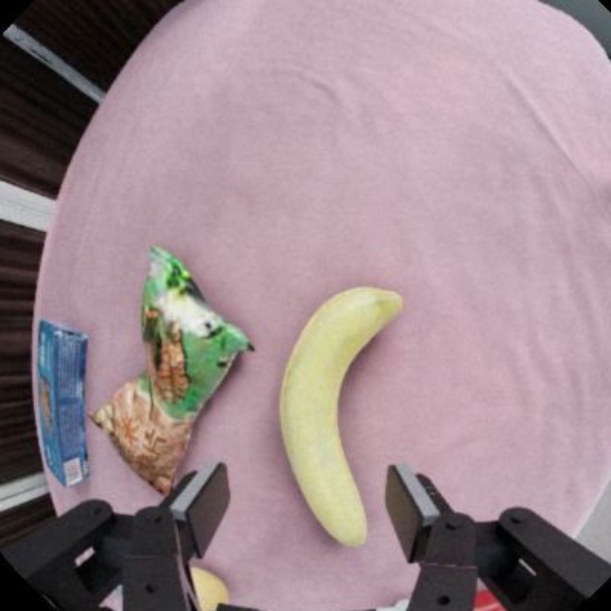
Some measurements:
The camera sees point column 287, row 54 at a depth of 7.8 in.
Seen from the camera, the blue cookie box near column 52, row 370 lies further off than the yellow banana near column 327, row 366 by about 2.2 in.
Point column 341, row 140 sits 7.1 in from the camera.
